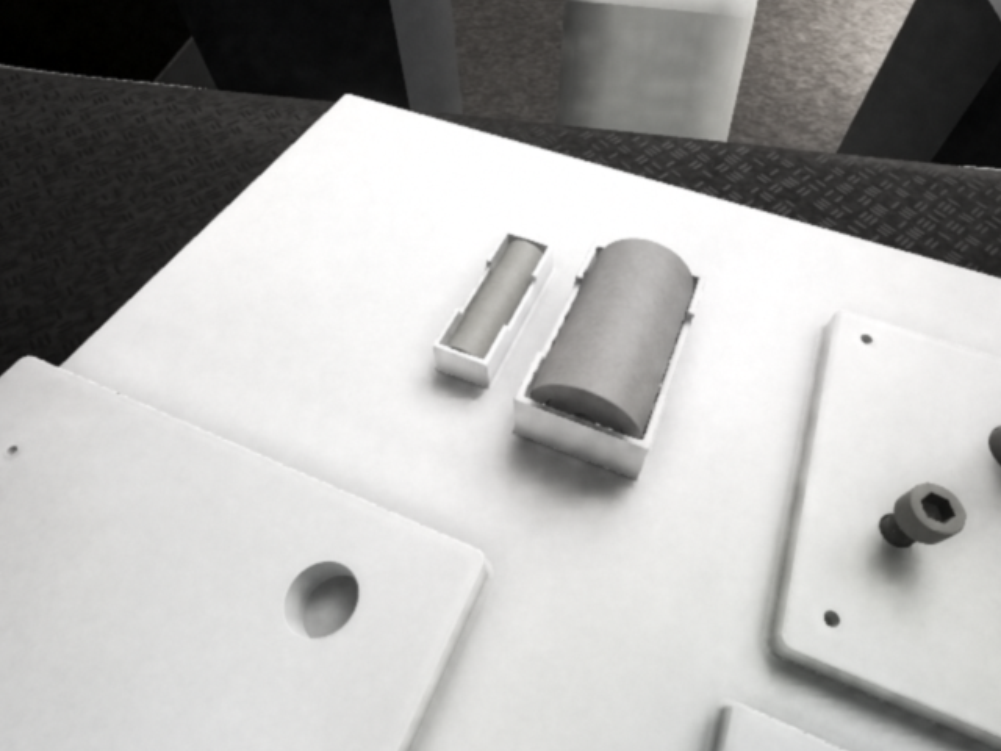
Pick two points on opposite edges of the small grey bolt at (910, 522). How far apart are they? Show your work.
Physical span ≈ 2.1 cm
Endpoints: (883, 536), (957, 499)
Span in pixels = √((957 − 883)² + (536 − 499)²) = 83 px
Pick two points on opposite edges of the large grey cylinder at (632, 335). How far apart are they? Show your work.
Physical span ≈ 3.1 cm
Endpoints: (571, 312), (672, 350)
Span in pixels = √((672 − 571)² + (350 − 312)²) = 108 px
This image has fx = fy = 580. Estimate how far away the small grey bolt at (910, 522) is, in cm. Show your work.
Depth = focal length × physical span ÷ span in pixels = 580 × 2.1 ÷ 83 = 14.7 cm
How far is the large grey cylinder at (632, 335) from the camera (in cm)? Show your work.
Depth = focal length × physical span ÷ span in pixels = 580 × 3.1 ÷ 108 = 16.6 cm
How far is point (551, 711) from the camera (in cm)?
13.7
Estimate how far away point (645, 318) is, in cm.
16.2
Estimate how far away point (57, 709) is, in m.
0.123
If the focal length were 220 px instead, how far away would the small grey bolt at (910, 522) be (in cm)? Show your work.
Depth = focal length × physical span ÷ span in pixels = 220 × 2.1 ÷ 83 = 5.6 cm
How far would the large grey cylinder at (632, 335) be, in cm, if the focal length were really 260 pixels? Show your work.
Depth = focal length × physical span ÷ span in pixels = 260 × 3.1 ÷ 108 = 7.5 cm
